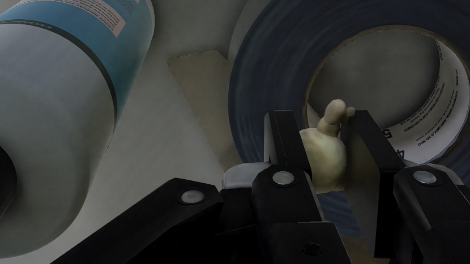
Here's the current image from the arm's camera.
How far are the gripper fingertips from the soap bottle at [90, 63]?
The Euclidean distance from the gripper fingertips to the soap bottle at [90, 63] is 8 centimeters.
